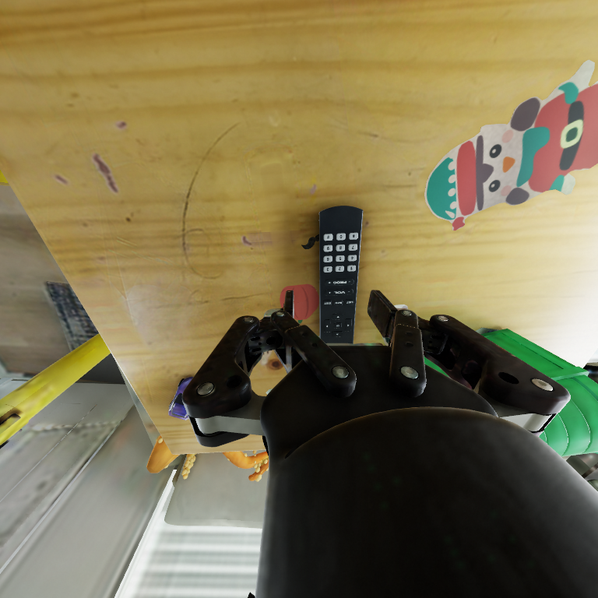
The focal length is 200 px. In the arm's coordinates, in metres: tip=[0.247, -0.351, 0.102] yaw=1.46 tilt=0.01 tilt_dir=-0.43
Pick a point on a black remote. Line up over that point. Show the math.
Black remote: at (343, 223)
Where the gripper would land: (326, 288)
Error right in the image ≈ 0.012 m
Error up in the image ≈ 0.059 m
Image right, in the arm's axes = (cos(yaw), sin(yaw)) = (cos(1.46), sin(1.46)) = (0.111, 0.994)
Image up, in the arm's axes = (-sin(yaw), cos(yaw)) = (-0.994, 0.111)
Move = error right * image right + error up * image up = 0.012 * (0.111, 0.994) + 0.059 * (-0.994, 0.111) = (-0.057, 0.018) m
Goal = tip + move = (0.247, -0.351) + (-0.057, 0.018) = (0.190, -0.333) m
Distance to move = sqrt((-0.057)^2 + 0.018^2) = 0.060 m
Lined up before moving (within 0.02 m)? 0.060 >= 0.02, so no
